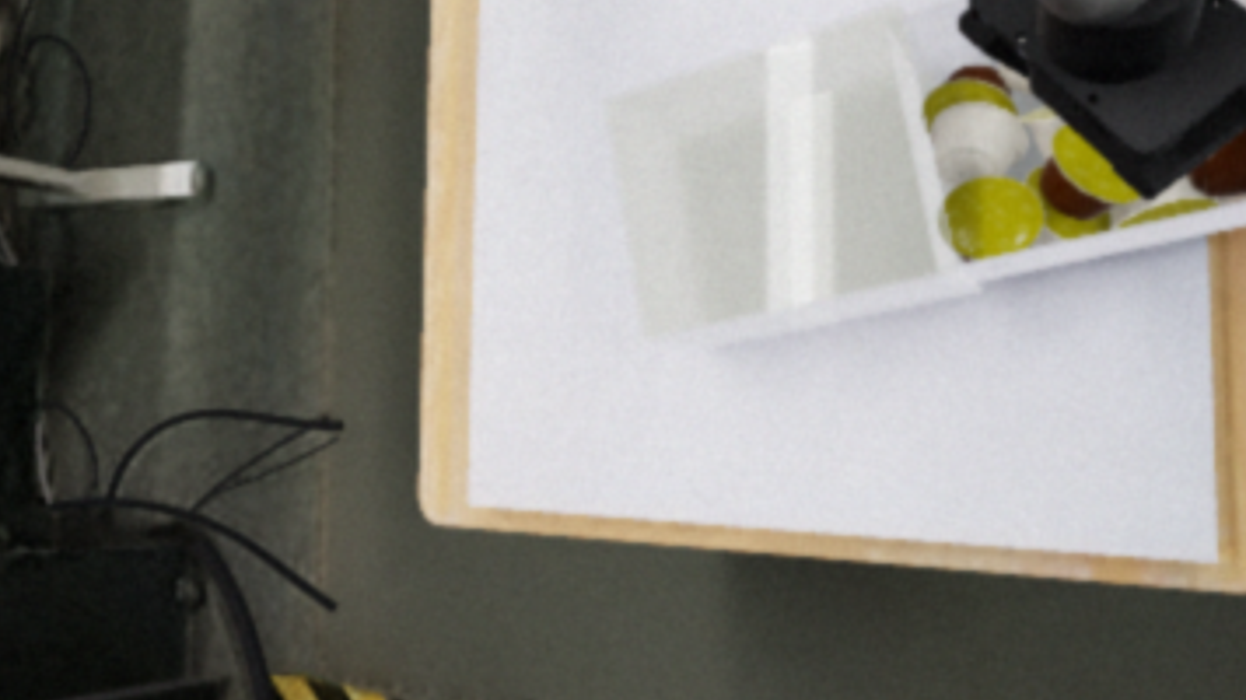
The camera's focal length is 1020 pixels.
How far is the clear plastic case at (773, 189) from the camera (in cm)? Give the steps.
Actual size ≈ 18.4 cm
Edge pixels: (623, 230), (930, 147)
Size in the image = √((930 - 623)² + (230 - 147)²) = 318 px
Distance = focal length × actual size / size in the image = 1020 × 18.4 / 318 = 59.0 cm
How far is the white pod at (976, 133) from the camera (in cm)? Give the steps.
Actual size ≈ 4.5 cm
Edge pixels: (967, 101), (988, 174)
Size in the image = √((988 - 967)² + (174 - 101)²) = 76 px
Distance = focal length × actual size / size in the image = 1020 × 4.5 / 76 = 60.4 cm
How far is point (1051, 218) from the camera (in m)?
0.572
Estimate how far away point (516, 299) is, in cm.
78.8
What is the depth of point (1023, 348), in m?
0.622
